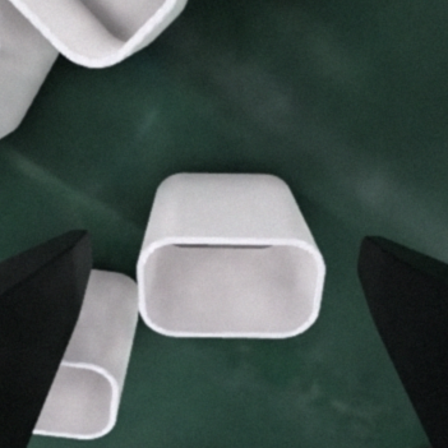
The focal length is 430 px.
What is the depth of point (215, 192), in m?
0.118
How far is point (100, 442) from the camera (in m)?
0.180
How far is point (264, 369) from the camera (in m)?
0.164
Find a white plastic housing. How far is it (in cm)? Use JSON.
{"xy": [212, 254], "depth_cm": 13.7}
